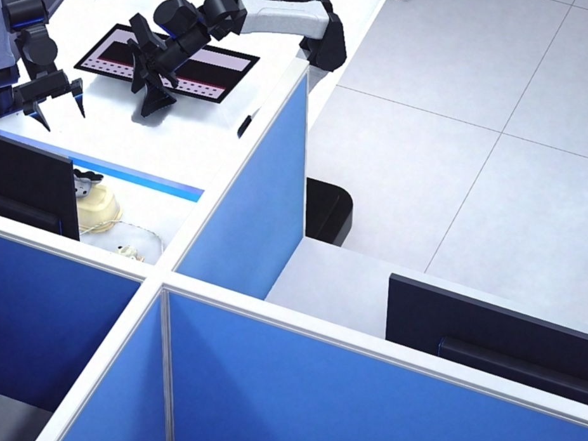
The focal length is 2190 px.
**What depth would a depth sensor at the camera report for the spot at <329, 115> in centimetres? Answer in JSON.**
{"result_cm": 588}

**Which is nearer in depth, the spot at <362, 191> or the spot at <470, 304>? Answer in JSON.**
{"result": "spot at <470, 304>"}

**How far is the spot at <281, 12> from where the picture was taken in centimetres? Answer in JSON.**
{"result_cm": 428}

**Where along the depth axis is the spot at <542, 427>, counting from the camera in centimetres? Answer in JSON.**
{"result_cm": 360}

**How much is the distance from the spot at <542, 427> to the spot at <362, 191> in centimetres? Answer in JSON.**
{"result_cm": 212}

**How much distance separates the camera from the spot at <85, 324> in centimetres? Answer in JSON.**
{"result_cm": 391}

**How far away from the viewer does the spot at <568, 332> sit in centimetres? Answer in JSON.**
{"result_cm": 372}

**If I drew a straight line from the spot at <568, 332> to the spot at <281, 12>, how long would it be in centimetres? Answer in JSON.**
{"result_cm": 96}

